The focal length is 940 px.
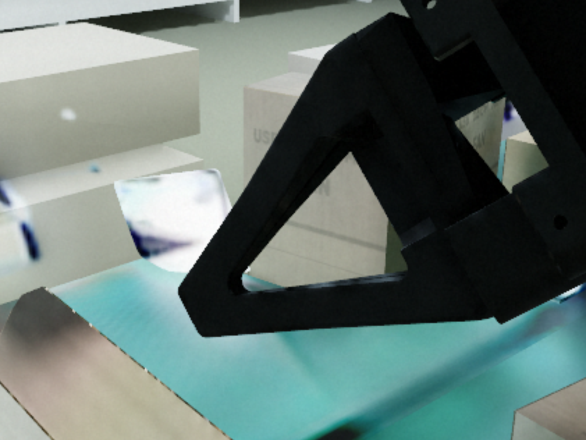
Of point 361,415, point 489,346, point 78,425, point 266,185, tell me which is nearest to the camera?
point 266,185

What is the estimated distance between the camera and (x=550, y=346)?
996 mm

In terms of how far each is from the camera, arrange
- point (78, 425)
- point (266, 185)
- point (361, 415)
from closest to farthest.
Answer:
1. point (266, 185)
2. point (78, 425)
3. point (361, 415)

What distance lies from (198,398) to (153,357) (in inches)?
3.61

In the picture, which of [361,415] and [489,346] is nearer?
[361,415]

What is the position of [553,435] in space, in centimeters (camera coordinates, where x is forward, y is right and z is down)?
(67.8, 18.3, 15.2)

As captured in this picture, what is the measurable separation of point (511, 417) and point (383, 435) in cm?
12.3

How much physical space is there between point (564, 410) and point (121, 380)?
20.64 inches

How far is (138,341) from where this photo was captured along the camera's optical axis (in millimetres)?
977

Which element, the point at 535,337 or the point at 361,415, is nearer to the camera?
the point at 361,415

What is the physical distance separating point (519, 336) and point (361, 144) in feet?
2.766

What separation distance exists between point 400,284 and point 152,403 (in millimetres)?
76

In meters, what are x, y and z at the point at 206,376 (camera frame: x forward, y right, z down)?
(0.917, -0.084, 0.153)

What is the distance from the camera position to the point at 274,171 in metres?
0.221

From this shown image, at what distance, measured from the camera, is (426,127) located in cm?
20.0

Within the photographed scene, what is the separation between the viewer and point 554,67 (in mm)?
186

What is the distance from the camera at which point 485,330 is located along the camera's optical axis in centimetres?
102.3

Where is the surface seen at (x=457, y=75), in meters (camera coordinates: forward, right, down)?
(0.230, 0.039, -0.035)

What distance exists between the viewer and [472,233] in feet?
0.560

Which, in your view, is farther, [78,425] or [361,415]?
[361,415]

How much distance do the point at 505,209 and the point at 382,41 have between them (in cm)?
5.3

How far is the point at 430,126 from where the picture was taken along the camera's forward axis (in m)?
0.199

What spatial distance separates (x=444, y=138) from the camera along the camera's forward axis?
199 mm
